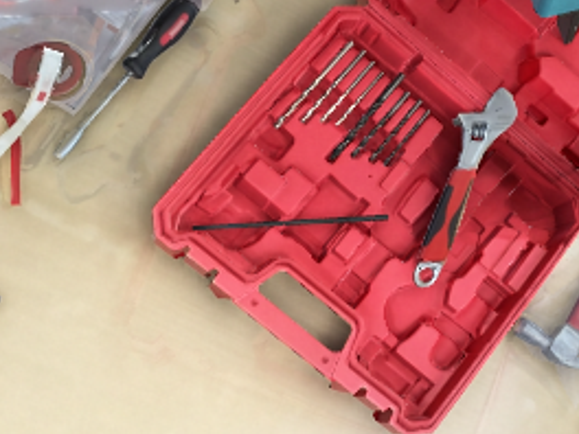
Could you estimate how far the point at [257, 119] is from the camera? Use cm. Digits only.
Answer:
90.4
Compute the depth of the adjustable wrench at [444, 224] in camera coordinates. Use cm. Digits only.
Answer:
90.2
Distance of the tape roll at [36, 58] from camera < 50 centimeters? Yes or no?
Answer:
no
If I'm looking through this camera, how far away is the point at [167, 62]? Use cm. Digits only.
Answer:
92.0
How far from the camera would you say the point at [349, 340] is? Use cm. Digits only.
Answer:
86.2
Depth to the point at [106, 277], please. Use cm. Digits only.
Answer:
87.2
If I'm looking through this camera, how far away is the point at [354, 244]? Use cm. Digits only.
Answer:
89.4
